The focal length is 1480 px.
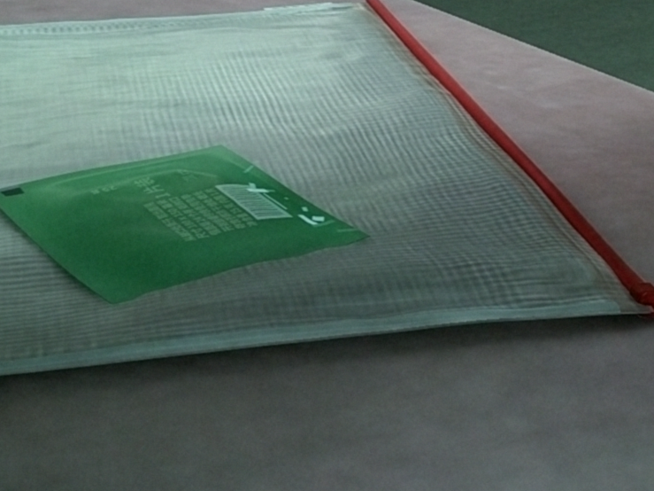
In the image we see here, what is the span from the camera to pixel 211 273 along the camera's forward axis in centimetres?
42.4

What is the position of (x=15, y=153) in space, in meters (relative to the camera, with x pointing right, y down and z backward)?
(-0.108, -0.032, -0.518)

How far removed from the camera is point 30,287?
42.4 cm

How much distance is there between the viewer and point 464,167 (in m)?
0.497

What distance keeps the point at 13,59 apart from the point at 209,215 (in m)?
0.208

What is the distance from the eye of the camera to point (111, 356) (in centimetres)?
37.4

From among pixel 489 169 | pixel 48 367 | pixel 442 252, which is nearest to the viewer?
pixel 48 367

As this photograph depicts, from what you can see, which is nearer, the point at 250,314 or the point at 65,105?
the point at 250,314

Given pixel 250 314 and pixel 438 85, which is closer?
pixel 250 314

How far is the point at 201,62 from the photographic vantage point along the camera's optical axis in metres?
0.615

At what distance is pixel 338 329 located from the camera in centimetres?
38.6

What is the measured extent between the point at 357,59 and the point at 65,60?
4.81 inches

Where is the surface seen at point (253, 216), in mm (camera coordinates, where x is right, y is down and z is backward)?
(-22, -9, -450)

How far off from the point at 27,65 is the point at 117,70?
40 mm

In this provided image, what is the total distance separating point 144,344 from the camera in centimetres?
37.8

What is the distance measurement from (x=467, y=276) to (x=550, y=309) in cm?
2.7

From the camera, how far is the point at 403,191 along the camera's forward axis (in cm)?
48.1

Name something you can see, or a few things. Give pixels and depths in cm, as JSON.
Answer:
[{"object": "green flat packet", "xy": [110, 223], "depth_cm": 44.7}]
